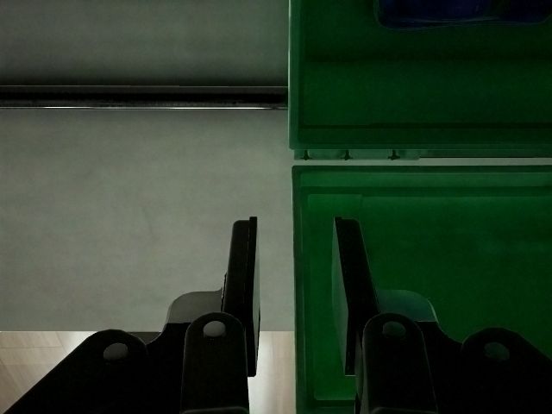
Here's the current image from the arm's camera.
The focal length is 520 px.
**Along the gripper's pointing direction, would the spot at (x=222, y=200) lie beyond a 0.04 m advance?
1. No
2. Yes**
2

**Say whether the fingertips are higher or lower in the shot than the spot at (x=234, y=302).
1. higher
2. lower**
1

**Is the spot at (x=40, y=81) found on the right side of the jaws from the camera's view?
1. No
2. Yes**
1

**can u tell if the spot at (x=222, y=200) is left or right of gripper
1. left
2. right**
1

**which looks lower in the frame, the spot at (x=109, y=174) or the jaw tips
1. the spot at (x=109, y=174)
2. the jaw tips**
2

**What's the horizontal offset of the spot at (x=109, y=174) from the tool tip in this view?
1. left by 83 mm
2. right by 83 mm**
1

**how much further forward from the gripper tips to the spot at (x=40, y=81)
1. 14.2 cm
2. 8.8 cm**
2

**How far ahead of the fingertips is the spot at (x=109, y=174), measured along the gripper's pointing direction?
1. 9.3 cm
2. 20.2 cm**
1

